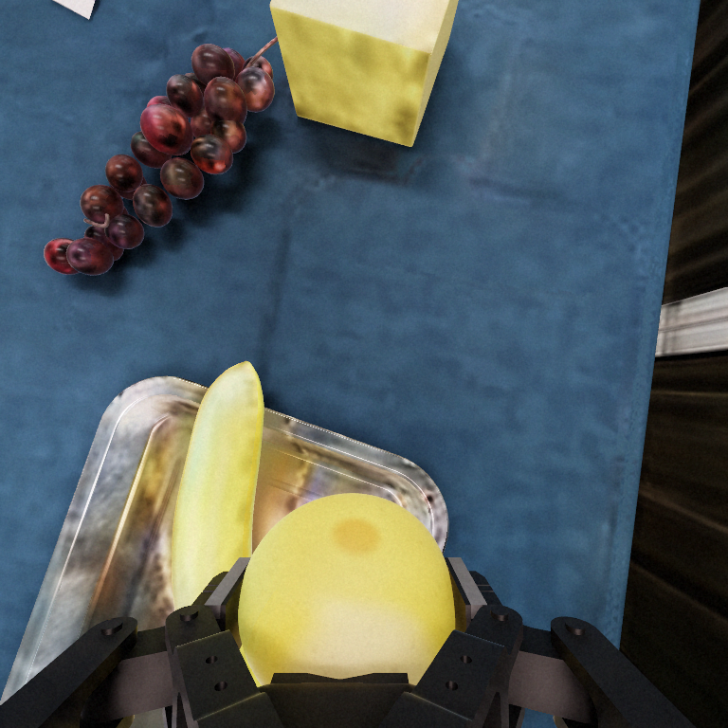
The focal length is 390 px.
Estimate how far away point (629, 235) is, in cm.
22.4
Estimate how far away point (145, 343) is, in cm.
22.2
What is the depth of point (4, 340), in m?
0.22
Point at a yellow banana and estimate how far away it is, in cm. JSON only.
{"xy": [204, 488], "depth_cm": 17.8}
